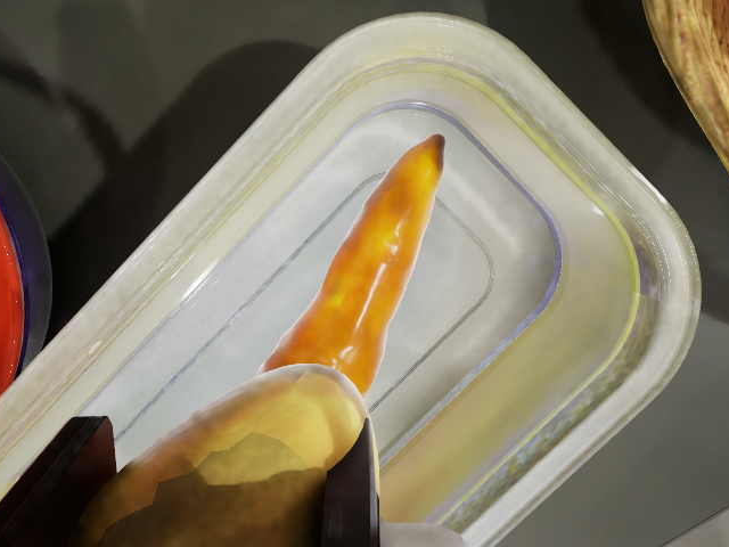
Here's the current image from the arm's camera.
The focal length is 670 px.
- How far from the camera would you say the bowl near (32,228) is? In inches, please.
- 7.9 in
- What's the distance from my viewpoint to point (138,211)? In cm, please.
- 23.1 cm
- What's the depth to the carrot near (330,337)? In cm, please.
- 20.5 cm
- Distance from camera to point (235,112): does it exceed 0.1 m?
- yes
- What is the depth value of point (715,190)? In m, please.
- 0.231 m
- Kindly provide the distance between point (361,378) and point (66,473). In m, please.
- 0.120 m
